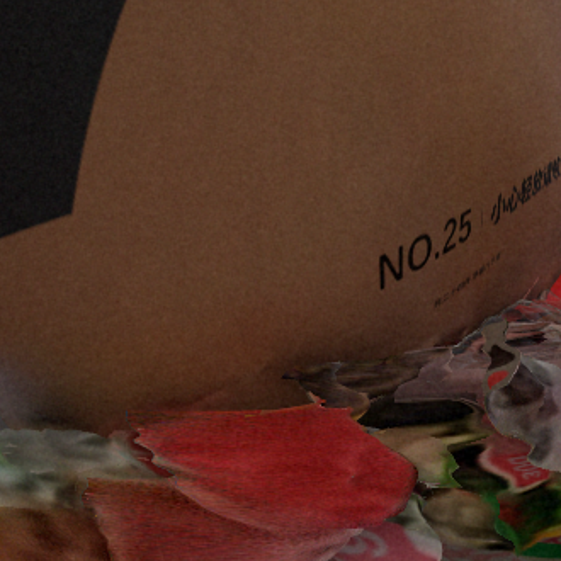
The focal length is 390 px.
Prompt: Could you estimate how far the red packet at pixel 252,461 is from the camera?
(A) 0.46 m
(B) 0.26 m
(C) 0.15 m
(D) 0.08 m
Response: C

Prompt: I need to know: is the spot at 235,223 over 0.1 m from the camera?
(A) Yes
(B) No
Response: A

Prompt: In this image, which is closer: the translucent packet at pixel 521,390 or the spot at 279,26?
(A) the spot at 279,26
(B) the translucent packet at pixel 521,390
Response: A

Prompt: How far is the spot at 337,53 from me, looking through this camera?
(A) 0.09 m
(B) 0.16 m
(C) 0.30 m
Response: B

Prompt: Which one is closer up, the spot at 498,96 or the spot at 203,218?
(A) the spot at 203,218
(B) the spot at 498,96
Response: A

